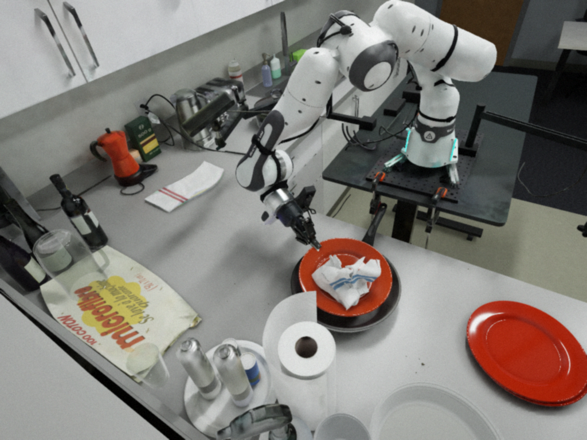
depth to the red plate @ (521, 346): 86 centimetres
excess range of the red moka pot @ (113, 144) relative to the spot at pixel (563, 366): 58 centimetres
direct distance the red moka pot @ (113, 144)–the dark wine bottle @ (30, 232): 49 centimetres
